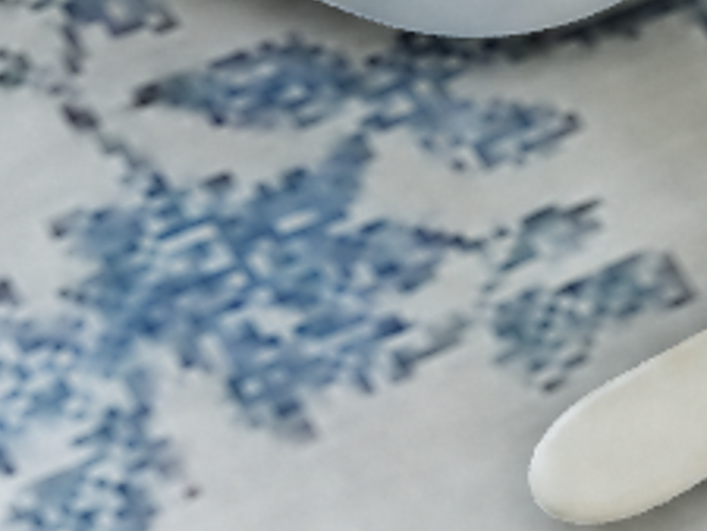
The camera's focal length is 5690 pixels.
1. What depth does the camera see the surface at (520, 240) at? Answer in a sentence.
Relative to the camera, the surface at (520, 240) sits at a depth of 54.5 cm.
2. So how far away from us is the surface at (428, 124) in this picture? Answer in a sentence.
Looking through the camera, the surface at (428, 124) is about 55.4 cm away.
3. What distance separates the surface at (520, 120) from the camera? Answer in a sentence.
Looking through the camera, the surface at (520, 120) is about 55.4 cm away.
4. Looking at this photo, what's the depth of the surface at (221, 193)? Answer in a sentence.
The distance from the camera to the surface at (221, 193) is 55.0 cm.
5. please estimate depth for the surface at (158, 432)
Answer in a sentence.
From the lens, the surface at (158, 432) is about 53.6 cm away.
6. Checking: how far is the surface at (630, 344) from my camera right now? Answer in a sentence.
The camera's distance to the surface at (630, 344) comes out to 53.7 cm.
